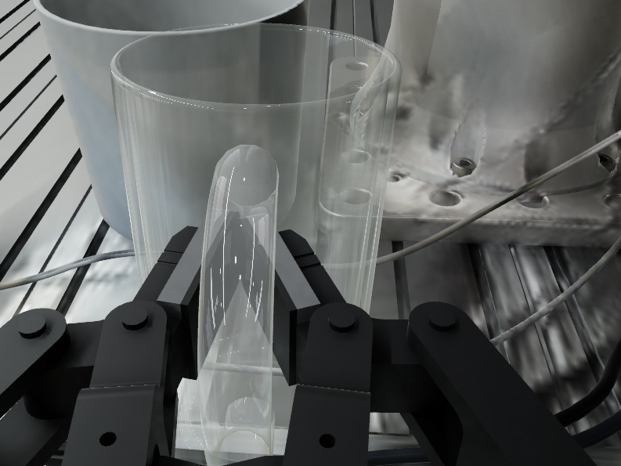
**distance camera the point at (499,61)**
about 13.1 in

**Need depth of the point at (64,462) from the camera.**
about 3.6 in

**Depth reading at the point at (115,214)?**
about 13.2 in

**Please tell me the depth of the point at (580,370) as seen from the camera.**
about 11.1 in

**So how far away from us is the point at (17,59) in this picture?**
about 20.9 in

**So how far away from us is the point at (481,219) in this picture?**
about 13.3 in

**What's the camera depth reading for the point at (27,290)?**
about 12.1 in

